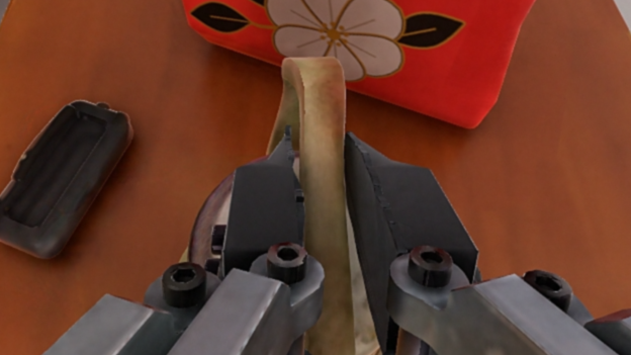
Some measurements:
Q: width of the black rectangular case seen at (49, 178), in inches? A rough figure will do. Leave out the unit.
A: 2
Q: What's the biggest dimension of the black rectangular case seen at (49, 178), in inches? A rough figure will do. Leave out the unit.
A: 4
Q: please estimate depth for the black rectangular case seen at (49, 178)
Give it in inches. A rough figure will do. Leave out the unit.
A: 13
